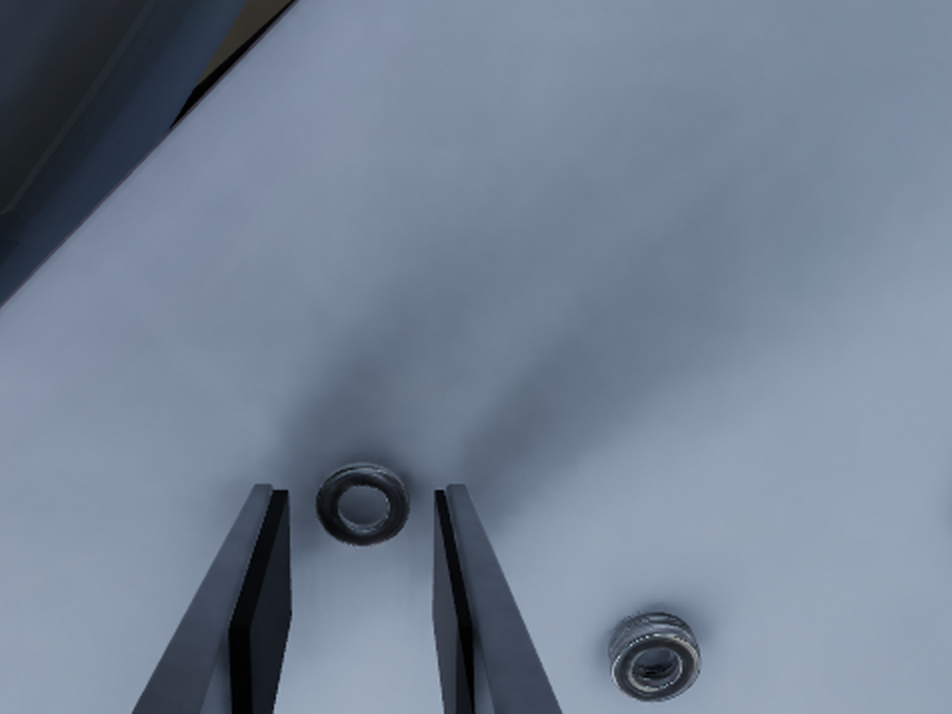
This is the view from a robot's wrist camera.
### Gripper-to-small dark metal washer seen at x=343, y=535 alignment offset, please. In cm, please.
0.4cm left and 0.1cm up to line up with the small dark metal washer seen at x=343, y=535.

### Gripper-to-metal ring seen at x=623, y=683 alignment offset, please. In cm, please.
5.8cm right and 3.5cm down to line up with the metal ring seen at x=623, y=683.

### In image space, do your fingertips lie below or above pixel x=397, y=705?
In the 2D image, the fingertips are above pixel x=397, y=705.

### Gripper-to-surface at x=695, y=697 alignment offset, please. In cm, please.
7.8cm right and 4.5cm down to line up with the surface at x=695, y=697.

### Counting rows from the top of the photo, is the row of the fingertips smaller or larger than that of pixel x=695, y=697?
The row number is smaller for the fingertips.

